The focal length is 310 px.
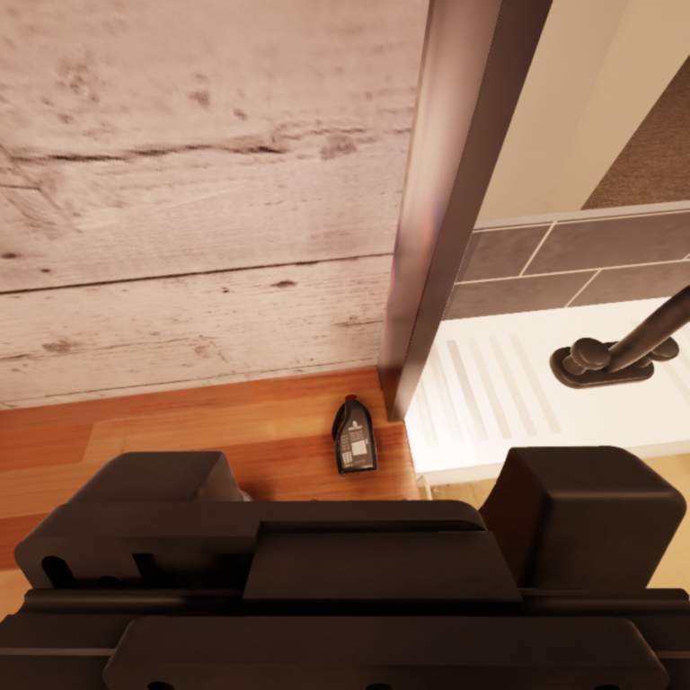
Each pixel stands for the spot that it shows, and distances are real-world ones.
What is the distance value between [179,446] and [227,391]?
0.049 m

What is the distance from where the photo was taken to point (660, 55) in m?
0.639

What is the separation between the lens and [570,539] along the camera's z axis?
0.046m

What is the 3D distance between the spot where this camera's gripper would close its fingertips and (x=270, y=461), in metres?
0.084

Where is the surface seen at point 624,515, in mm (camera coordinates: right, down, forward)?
(40, 24, 44)

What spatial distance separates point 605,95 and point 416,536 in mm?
1041

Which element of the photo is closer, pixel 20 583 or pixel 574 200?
pixel 20 583

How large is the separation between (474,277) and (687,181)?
166.1 centimetres

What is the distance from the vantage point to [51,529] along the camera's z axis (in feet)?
0.128

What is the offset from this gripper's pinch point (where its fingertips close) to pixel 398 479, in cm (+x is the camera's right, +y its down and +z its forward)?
(2.8, 1.0, 5.3)

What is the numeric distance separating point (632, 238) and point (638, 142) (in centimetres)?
174.8

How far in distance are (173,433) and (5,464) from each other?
0.113m

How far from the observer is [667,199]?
114.0cm

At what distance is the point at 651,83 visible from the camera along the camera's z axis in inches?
26.80

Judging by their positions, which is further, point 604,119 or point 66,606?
point 604,119

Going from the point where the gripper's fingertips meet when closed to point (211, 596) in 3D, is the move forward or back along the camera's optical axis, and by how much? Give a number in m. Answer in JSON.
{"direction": "back", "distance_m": 0.113}

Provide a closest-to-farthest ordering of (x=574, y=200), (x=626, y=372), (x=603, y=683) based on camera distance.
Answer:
(x=603, y=683) → (x=626, y=372) → (x=574, y=200)

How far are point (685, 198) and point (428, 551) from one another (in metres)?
1.752

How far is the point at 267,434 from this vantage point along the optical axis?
222 millimetres

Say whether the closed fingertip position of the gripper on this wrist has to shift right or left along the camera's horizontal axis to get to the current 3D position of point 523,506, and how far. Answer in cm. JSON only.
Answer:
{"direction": "right", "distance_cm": 2.1}

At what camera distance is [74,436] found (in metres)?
0.224

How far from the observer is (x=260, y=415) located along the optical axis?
22.9 cm

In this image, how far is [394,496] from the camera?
0.654ft

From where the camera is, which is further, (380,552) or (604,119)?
(604,119)

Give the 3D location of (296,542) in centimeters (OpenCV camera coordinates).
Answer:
(-0.6, 2.4, 3.8)

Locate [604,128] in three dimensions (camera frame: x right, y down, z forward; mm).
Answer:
(626, -522, 754)

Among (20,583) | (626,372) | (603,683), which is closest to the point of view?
(603,683)
